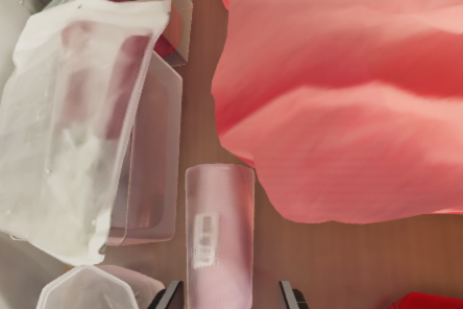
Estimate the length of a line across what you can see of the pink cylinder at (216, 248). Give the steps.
Real size ≈ 4.8 cm
Edges: (186, 248), (253, 248)
Size in the image = 253 - 186 = 67 px
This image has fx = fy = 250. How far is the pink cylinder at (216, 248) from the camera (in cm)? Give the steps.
Depth = focal length * real size / size in the image = 250 * 4.8 / 67 = 17.9 cm
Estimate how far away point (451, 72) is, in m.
0.096
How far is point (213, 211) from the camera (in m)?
0.175
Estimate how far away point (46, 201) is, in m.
0.170
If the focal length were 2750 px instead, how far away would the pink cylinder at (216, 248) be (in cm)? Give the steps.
Depth = focal length * real size / size in the image = 2750 * 4.8 / 67 = 197.0 cm
